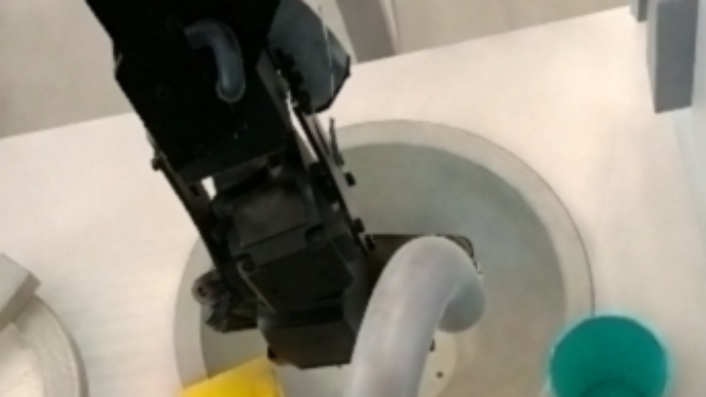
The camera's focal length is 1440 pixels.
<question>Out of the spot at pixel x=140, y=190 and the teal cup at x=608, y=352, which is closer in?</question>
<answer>teal cup at x=608, y=352</answer>
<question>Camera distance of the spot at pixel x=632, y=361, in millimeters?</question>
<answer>503</answer>
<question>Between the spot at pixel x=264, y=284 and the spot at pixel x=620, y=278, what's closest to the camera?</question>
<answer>spot at pixel x=264, y=284</answer>
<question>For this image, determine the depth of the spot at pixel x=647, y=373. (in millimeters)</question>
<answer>500</answer>
